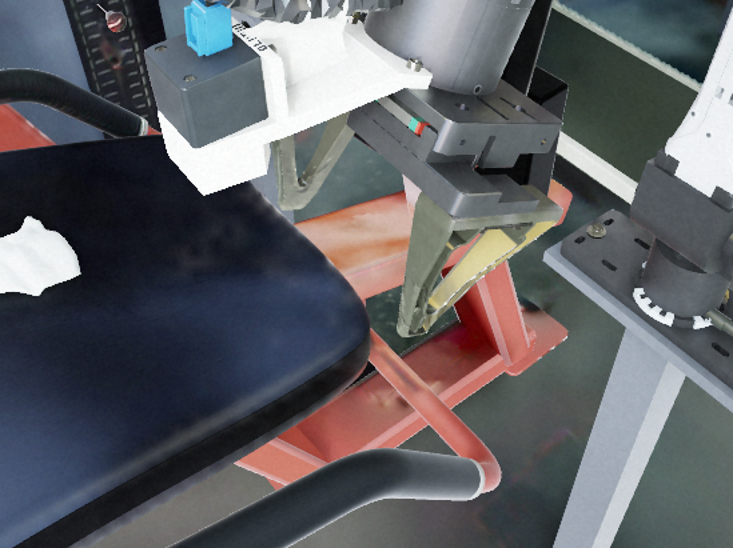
Q1. Please tell me the depth of the white wipe located at <20, 266> as seen from the camera. (in millimetres)
A1. 703

Q2. Assess if the point at <662, 27> is at a larger distance from the camera than the point at <586, 474>. Write 1 for yes and 0 for no.
A2. 1

Q3. Need depth of the point at <142, 6> from the camera. (in millimetres)
A3. 1345

Q4. Compare the point at <694, 38> with the point at <586, 267>: which one is closer to the camera?
A4. point at <586, 267>

Q5. Please identify which of the point at <298, 194> and the point at <91, 120> is nearest the camera.
A5. point at <298, 194>

